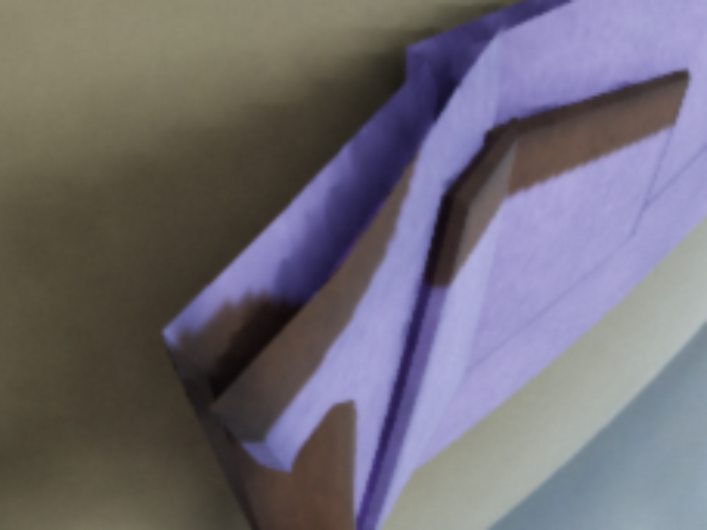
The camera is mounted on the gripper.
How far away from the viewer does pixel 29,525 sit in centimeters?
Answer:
12.2 centimetres
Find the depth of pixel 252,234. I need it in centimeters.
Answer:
10.7 centimetres
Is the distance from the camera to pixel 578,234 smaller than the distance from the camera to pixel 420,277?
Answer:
Nope
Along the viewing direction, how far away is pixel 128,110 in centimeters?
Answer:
7.7 centimetres
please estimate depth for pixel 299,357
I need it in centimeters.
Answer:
6.1 centimetres
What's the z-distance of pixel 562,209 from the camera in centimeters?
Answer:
13.4 centimetres
